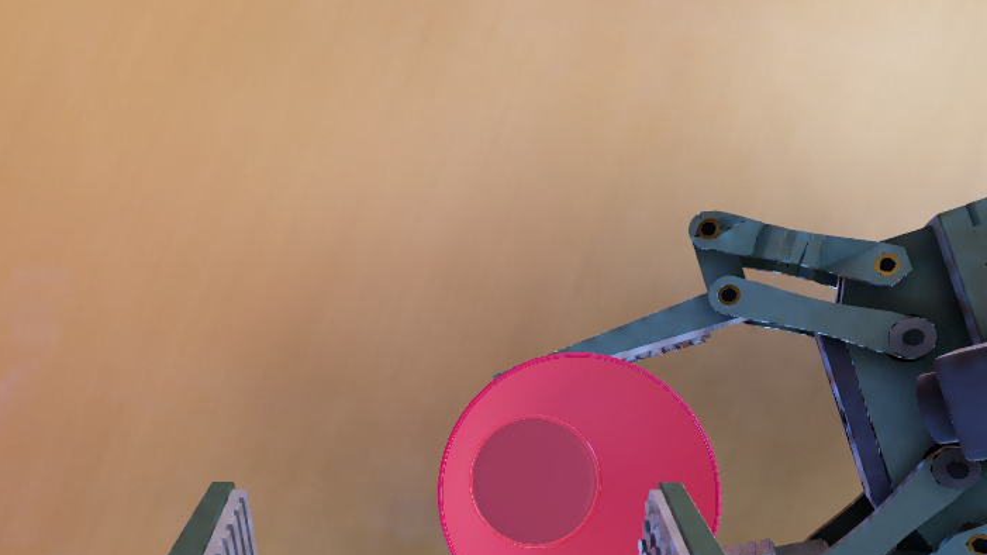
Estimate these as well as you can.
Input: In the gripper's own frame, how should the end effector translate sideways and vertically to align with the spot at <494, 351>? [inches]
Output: Right by 0.9 inches / down by 2.0 inches
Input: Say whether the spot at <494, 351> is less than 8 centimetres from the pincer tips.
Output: No
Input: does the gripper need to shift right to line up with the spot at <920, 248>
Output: Yes
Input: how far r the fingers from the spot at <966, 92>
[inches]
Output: Approximately 15.1 inches
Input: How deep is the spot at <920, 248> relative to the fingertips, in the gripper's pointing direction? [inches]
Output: Approximately 1.9 inches
